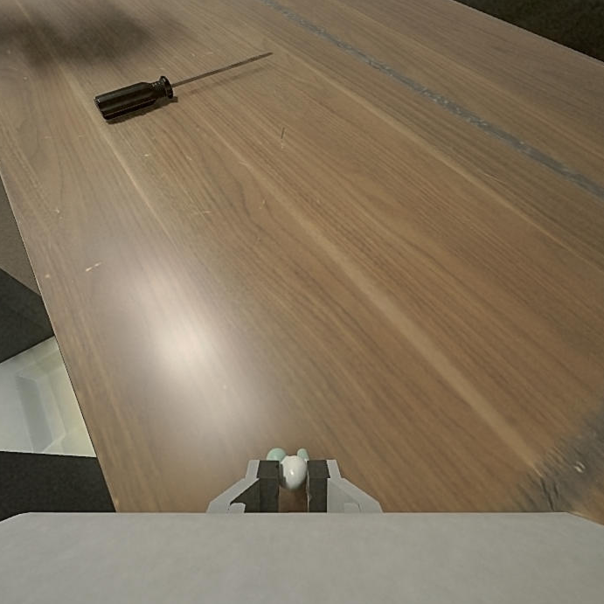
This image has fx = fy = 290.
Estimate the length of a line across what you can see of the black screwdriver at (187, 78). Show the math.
Real span ≈ 23.3 cm
Edge pixels: (97, 109), (269, 52)
Span in the image = sqrt((269 - 97)^2 + (109 - 52)^2) = 181 px
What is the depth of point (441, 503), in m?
0.168
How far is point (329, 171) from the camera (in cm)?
29.9
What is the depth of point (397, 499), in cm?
16.9
